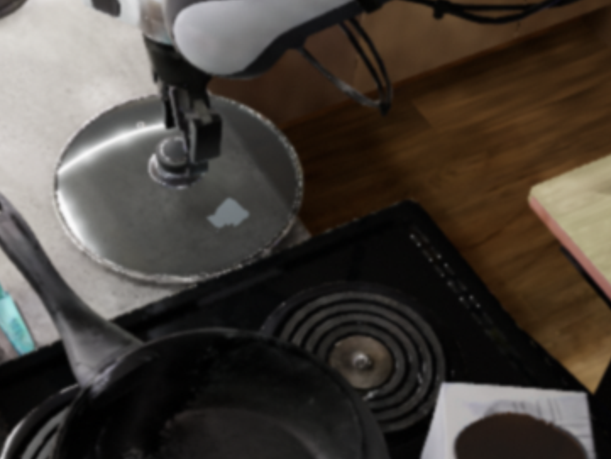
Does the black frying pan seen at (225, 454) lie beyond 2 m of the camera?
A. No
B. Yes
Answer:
A
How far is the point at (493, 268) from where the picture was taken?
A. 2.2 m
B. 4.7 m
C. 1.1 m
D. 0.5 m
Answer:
A
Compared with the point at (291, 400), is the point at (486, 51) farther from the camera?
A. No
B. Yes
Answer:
B
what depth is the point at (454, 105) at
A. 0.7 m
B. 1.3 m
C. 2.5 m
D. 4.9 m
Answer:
C
